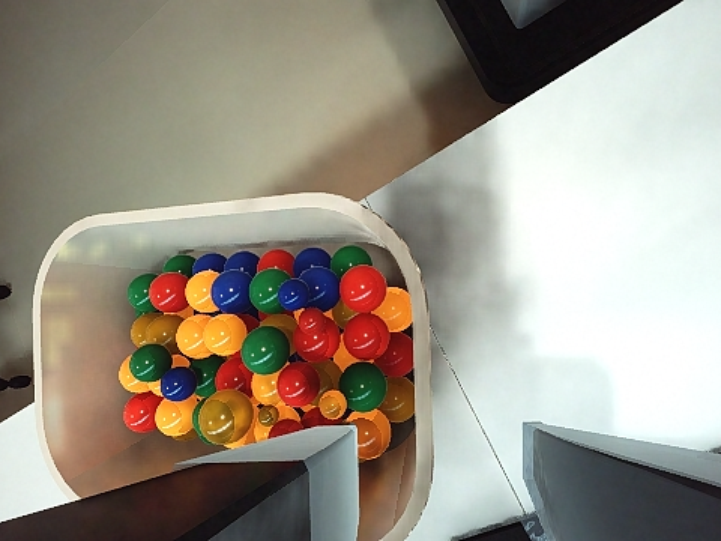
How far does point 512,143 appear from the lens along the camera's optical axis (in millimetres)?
131

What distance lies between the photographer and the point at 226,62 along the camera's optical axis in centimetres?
113.3

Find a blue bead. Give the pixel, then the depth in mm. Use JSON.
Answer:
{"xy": [171, 385], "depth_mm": 139}

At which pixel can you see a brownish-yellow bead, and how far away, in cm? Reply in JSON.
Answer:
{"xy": [230, 406], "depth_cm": 12.6}

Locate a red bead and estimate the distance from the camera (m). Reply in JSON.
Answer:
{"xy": [301, 392], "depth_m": 0.116}

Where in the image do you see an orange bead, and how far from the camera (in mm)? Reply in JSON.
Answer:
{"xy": [218, 341], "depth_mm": 128}

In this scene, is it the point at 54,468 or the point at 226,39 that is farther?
the point at 226,39

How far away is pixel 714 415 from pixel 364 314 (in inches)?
5.22

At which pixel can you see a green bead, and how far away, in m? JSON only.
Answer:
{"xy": [156, 359], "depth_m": 0.143}

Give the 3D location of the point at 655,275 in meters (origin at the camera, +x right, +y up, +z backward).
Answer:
(0.111, -0.002, -0.113)

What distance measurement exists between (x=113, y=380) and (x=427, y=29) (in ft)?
3.439

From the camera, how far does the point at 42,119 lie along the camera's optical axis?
1453 mm

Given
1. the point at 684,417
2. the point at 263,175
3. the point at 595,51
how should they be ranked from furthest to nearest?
the point at 263,175 > the point at 595,51 > the point at 684,417

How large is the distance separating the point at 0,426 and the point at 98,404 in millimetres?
145

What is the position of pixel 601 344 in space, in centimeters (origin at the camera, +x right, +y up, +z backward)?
(9.4, -2.9, -11.9)

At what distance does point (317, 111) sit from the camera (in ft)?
3.320

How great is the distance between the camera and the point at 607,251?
0.119 meters

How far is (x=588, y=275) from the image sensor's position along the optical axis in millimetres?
121

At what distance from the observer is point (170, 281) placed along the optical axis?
0.157 meters

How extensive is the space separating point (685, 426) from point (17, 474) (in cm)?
37.5

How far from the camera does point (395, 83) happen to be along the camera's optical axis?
3.025 feet

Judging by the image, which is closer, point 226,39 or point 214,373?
point 214,373
